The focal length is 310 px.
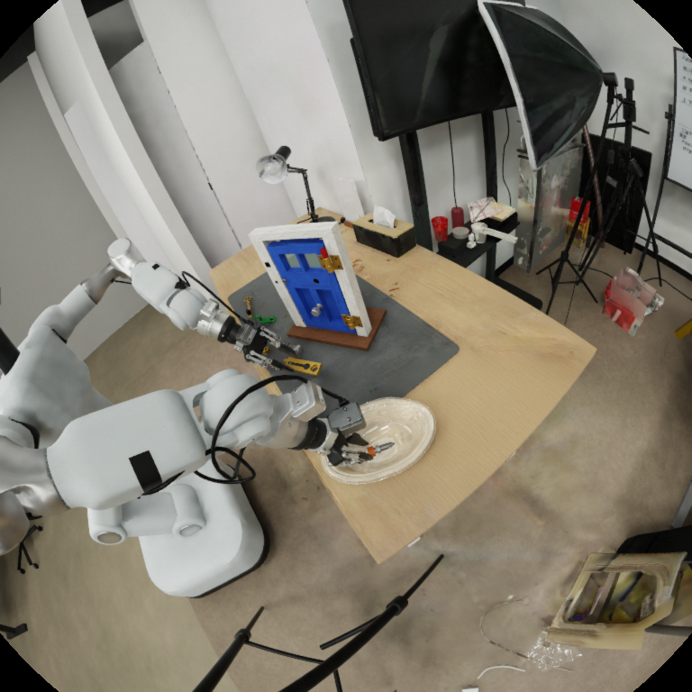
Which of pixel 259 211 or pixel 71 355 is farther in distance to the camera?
pixel 259 211

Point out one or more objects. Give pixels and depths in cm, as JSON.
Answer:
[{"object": "door", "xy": [316, 281], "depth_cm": 70.7}, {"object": "tissue box", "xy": [410, 240], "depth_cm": 99.4}]

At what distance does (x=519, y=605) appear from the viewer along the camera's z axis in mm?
732

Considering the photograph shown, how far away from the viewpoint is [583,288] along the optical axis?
1.587 meters

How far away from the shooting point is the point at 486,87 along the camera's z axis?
2.525 ft

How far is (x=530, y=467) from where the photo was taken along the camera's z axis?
3.556 feet

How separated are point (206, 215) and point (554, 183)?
2.186 metres

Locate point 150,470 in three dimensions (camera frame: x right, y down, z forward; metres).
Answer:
(-0.197, 0.126, 0.252)

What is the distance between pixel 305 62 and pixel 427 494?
4.346 ft

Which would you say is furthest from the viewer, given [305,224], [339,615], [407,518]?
[339,615]

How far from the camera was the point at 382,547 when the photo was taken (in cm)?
46.8

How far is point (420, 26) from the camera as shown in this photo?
1.738 feet

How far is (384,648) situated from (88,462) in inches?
48.32

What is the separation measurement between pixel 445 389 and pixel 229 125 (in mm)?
1713

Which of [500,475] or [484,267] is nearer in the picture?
[500,475]

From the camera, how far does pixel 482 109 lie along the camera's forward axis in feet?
2.706

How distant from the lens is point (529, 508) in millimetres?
975

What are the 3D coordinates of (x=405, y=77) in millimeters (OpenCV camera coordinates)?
(166, -754, 628)
